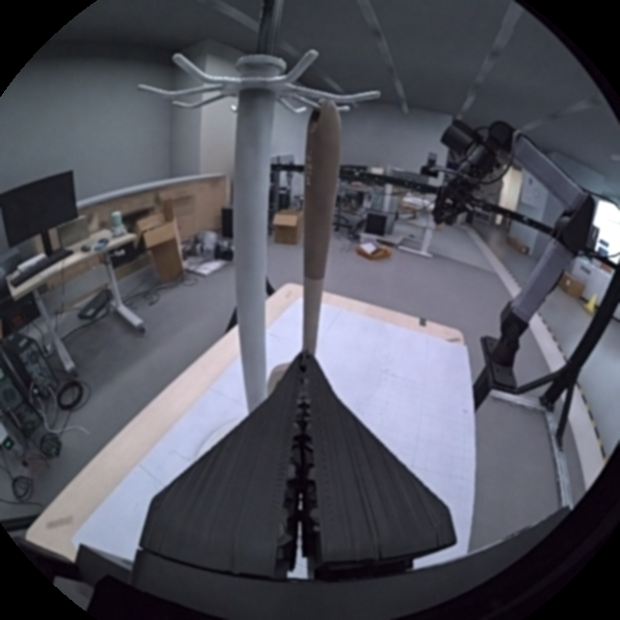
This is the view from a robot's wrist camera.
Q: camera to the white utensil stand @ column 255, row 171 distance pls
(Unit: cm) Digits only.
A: 11.1
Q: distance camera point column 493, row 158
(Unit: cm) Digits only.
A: 37.1
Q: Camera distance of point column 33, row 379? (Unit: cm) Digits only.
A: 77.9
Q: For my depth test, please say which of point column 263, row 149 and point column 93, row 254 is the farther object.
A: point column 93, row 254
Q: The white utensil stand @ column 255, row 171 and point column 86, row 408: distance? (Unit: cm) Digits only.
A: 151.4
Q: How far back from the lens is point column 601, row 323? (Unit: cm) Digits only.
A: 75.0
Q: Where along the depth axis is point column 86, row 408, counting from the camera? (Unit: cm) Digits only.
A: 92.6
